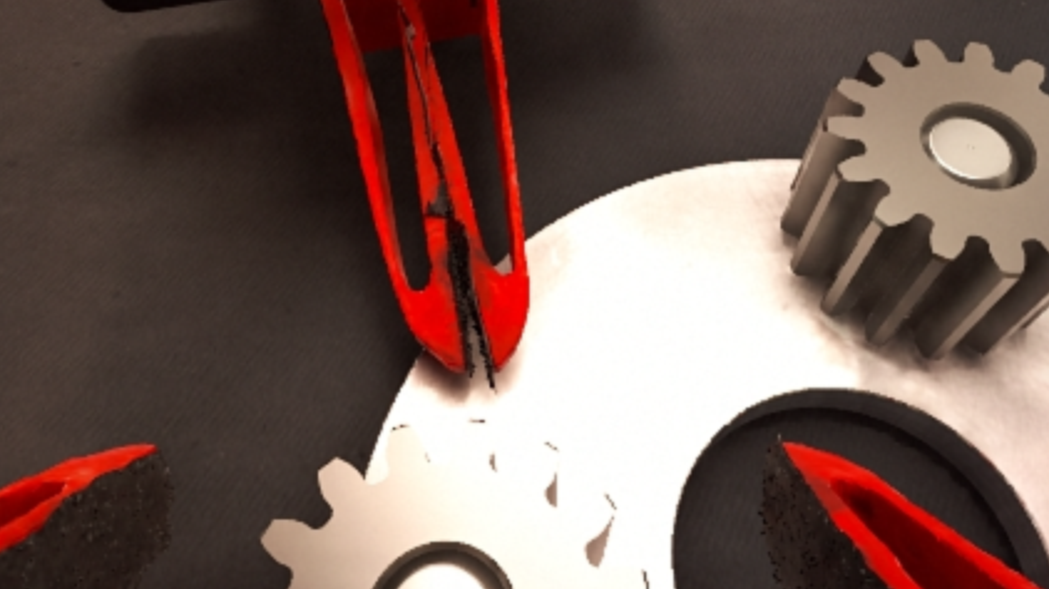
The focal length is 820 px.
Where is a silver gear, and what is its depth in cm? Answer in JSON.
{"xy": [933, 257], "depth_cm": 10.4}
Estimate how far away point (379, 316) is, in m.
0.138
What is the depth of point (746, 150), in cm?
15.8
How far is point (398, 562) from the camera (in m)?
0.084
